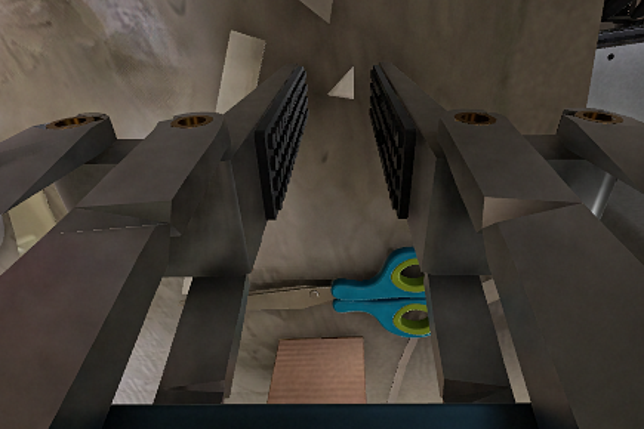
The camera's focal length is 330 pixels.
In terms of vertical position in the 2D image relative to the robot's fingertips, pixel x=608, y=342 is further down.
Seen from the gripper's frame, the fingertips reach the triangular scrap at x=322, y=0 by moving 6 mm left, 31 mm up and 12 mm forward.
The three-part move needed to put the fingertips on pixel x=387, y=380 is 34 mm right, 207 mm down and 13 mm forward.
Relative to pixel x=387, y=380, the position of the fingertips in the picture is higher.
